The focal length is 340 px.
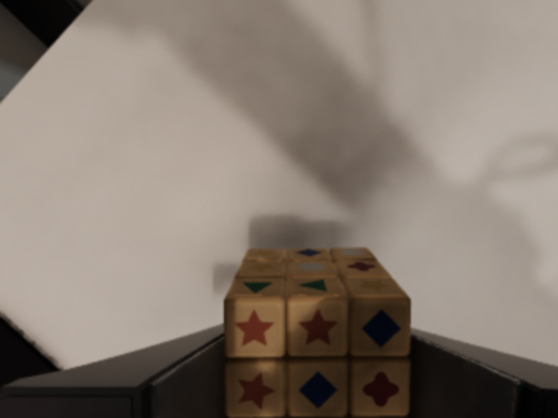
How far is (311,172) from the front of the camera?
191 mm

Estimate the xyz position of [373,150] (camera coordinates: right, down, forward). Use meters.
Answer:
(0.054, -0.034, 0.187)

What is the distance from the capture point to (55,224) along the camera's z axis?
20.4 cm

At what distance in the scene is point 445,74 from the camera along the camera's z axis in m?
0.176

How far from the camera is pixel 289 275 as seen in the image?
126 millimetres

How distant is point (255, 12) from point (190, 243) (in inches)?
5.28

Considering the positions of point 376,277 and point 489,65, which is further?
point 489,65

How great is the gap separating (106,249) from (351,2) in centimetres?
19.6

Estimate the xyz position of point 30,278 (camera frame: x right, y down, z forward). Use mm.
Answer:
(-144, 38, 212)

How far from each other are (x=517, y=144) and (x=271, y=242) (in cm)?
14.9

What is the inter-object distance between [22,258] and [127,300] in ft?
0.213

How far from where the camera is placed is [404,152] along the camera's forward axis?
0.610 ft

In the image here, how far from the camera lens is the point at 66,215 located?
0.203m

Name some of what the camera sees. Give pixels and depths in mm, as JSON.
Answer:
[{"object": "multicoloured cube", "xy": [295, 381], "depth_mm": 110}]

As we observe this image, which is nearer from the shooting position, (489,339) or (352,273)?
(352,273)

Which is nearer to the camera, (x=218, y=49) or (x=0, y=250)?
(x=218, y=49)

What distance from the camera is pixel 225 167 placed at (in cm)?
19.3

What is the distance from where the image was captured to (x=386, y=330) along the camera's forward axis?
0.106m
